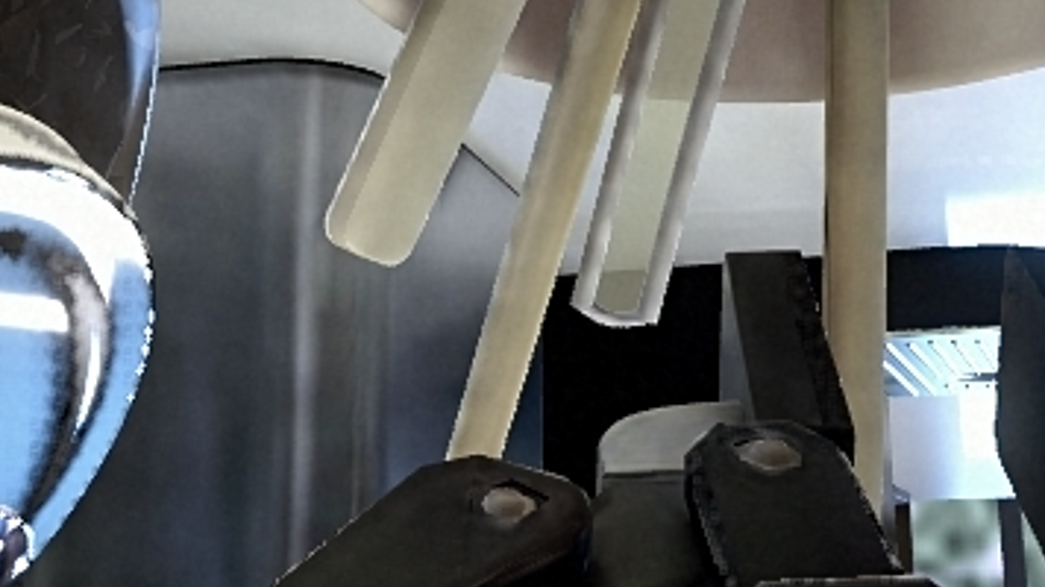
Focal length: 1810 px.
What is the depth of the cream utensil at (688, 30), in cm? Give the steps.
Actual size ~ 1.1 cm
Opposite edges: (643, 18), (733, 43)
Size in pixels = sqrt((733 - 643)**2 + (43 - 18)**2) = 93 px
Distance = focal length * actual size / size in pixels = 1810 * 1.1 / 93 = 21.4 cm
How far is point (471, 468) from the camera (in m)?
0.123
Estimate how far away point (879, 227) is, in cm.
21.0
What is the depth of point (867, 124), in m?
0.207
